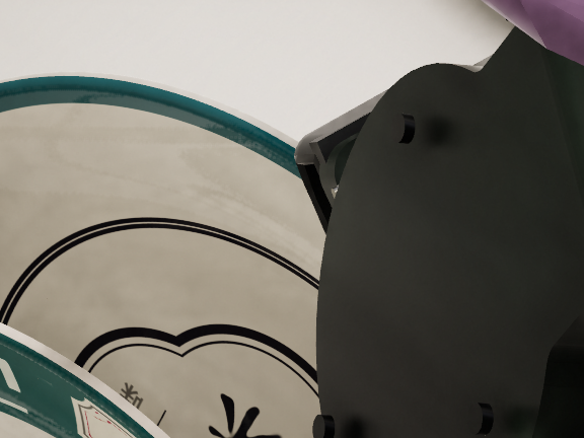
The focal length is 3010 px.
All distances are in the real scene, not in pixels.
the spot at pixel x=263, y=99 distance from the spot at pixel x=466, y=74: 43.1 centimetres
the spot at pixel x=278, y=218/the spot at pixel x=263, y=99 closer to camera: the spot at pixel x=278, y=218
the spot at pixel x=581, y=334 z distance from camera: 30.8 centimetres
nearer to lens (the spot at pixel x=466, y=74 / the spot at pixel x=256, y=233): the spot at pixel x=466, y=74
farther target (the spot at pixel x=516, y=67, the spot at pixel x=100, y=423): the spot at pixel x=100, y=423
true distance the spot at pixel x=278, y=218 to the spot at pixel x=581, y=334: 24.0 centimetres
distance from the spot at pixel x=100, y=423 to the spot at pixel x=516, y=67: 19.9 centimetres
